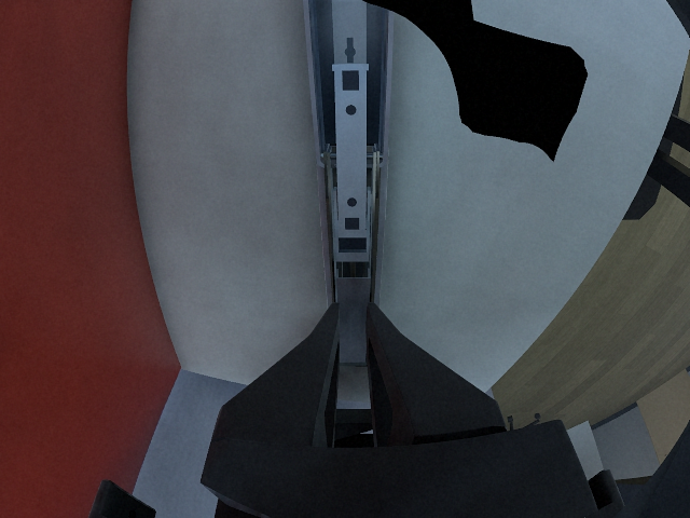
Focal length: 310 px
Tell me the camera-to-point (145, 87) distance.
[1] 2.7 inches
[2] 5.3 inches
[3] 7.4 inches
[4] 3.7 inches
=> [4]
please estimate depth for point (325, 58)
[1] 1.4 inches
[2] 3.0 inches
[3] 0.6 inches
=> [2]
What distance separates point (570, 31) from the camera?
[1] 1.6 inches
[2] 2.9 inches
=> [2]
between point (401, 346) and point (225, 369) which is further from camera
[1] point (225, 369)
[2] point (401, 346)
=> [1]
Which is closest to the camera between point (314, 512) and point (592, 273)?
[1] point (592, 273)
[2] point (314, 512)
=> [2]
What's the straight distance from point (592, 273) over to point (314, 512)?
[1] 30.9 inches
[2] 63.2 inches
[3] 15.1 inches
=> [2]
